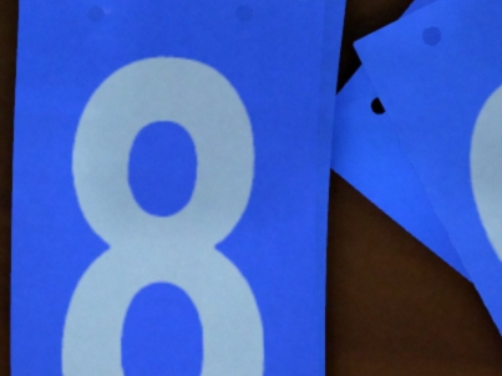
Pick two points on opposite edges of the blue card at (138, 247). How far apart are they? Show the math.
Physical span ≈ 7.8 cm
Endpoints: (11, 247), (316, 247)
Span in pixels = 316 - 11 = 305 px
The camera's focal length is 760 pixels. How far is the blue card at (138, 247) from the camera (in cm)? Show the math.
Distance = focal length · physical span / span in pixels = 760 · 7.8 / 305 = 19.4 cm
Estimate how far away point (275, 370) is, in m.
0.191
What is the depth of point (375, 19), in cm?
20.3
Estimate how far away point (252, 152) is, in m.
0.195
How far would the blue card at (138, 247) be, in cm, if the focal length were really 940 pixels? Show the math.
Distance = focal length · physical span / span in pixels = 940 · 7.8 / 305 = 24.0 cm
